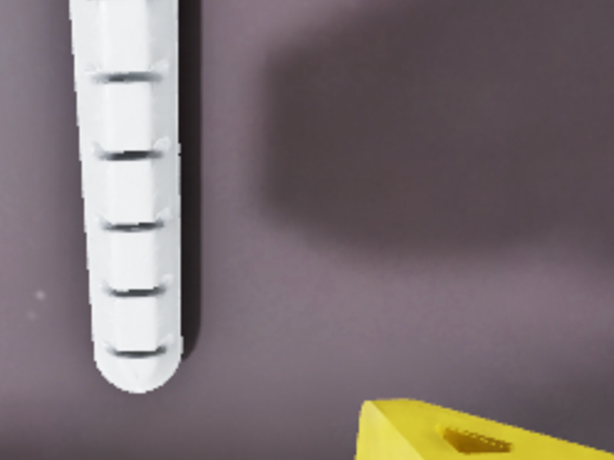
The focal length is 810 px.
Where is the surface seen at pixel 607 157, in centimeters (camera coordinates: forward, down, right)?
(18.0, -1.6, 5.7)

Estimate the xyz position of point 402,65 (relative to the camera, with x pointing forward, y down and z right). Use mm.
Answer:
(159, -32, 17)

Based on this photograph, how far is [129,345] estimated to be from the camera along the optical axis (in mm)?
165

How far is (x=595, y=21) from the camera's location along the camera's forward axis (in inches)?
6.39

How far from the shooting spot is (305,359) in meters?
0.19

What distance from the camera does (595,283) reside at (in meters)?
0.20

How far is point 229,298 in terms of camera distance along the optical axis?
181mm

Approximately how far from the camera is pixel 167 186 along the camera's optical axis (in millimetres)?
151

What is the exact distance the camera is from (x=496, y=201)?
180 millimetres

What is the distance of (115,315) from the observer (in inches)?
6.34

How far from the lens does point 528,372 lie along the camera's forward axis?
208 millimetres
